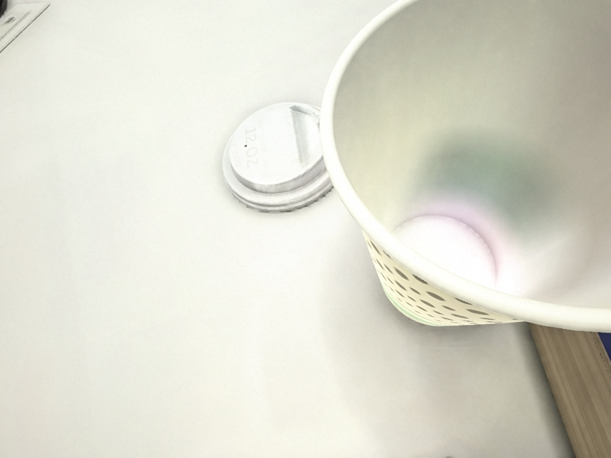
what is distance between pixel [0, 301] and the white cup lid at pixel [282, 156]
approximately 0.217 meters

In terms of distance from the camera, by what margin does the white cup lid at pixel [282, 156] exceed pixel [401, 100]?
approximately 0.091 meters

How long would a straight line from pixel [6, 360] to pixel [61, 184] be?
approximately 0.134 meters

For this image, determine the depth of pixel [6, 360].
approximately 0.185 meters

